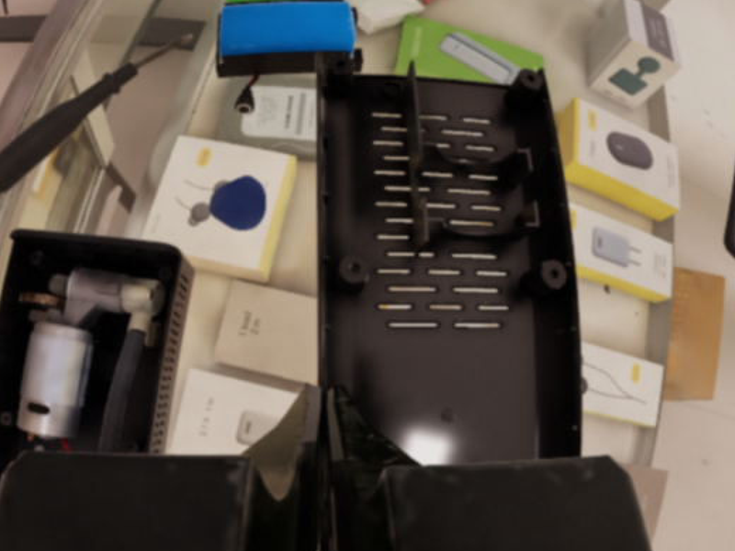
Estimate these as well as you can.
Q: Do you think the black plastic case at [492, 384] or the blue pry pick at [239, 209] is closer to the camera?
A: The black plastic case is closest.
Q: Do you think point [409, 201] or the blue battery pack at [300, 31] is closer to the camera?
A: Point [409, 201] is closest.
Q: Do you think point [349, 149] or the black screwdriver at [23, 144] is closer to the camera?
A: Point [349, 149] is closest.
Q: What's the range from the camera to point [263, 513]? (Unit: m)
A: The camera is 0.039 m from point [263, 513].
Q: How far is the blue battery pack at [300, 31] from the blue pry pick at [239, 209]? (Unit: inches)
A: Just about 3.9 in.
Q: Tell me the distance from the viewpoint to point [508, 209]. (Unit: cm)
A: Roughly 17.5 cm from the viewpoint.
